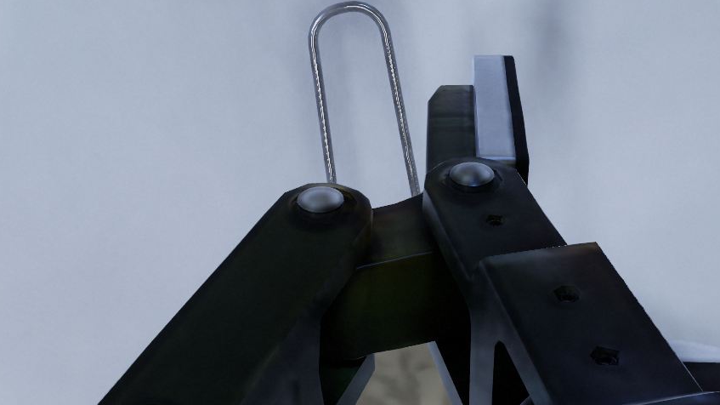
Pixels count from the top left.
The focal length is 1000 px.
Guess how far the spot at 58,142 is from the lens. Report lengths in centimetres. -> 24.4 cm
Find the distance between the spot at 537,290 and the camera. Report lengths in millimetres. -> 95 mm
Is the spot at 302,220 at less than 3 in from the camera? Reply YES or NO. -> NO
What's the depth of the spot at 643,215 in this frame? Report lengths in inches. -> 9.6 in
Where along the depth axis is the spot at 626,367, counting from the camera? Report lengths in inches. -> 3.4 in
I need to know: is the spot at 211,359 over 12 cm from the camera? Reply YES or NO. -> NO
